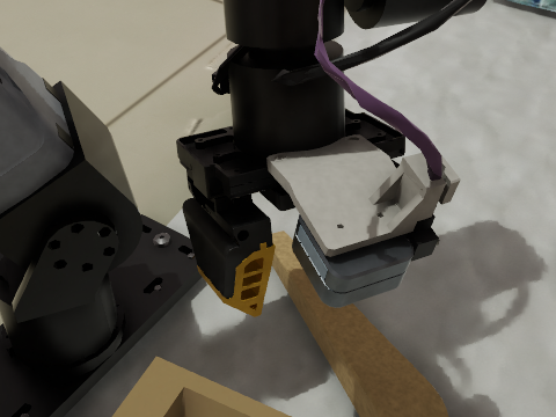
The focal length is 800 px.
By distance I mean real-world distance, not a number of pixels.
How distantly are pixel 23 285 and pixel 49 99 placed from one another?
0.09 meters

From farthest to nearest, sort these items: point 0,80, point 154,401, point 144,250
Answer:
point 144,250 > point 0,80 > point 154,401

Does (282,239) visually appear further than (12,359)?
Yes

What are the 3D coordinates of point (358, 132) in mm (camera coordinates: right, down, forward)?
(42, -40, 423)

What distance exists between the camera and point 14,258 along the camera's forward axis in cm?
38.5

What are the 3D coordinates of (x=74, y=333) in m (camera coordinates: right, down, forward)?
(-0.110, 0.067, 0.438)

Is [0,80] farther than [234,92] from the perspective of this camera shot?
No

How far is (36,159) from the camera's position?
0.35 meters

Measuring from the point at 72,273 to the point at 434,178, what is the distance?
182 mm

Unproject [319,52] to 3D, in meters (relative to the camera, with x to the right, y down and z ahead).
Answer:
(0.015, -0.055, 0.283)

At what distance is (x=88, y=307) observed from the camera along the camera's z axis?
434 millimetres

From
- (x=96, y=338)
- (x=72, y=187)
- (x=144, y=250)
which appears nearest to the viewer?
(x=72, y=187)

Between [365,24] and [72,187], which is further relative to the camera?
[365,24]

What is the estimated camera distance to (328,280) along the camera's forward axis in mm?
340

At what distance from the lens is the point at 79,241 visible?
15.01 inches

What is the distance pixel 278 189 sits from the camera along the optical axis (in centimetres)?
40.5

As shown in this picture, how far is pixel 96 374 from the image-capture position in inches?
18.13

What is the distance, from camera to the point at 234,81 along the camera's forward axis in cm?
38.3

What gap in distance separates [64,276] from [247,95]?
0.410 feet

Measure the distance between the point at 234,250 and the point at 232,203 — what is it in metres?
0.03

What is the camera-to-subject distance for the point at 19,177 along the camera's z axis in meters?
0.36

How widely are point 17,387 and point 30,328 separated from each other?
0.147 feet

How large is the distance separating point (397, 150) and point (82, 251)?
6.47 inches
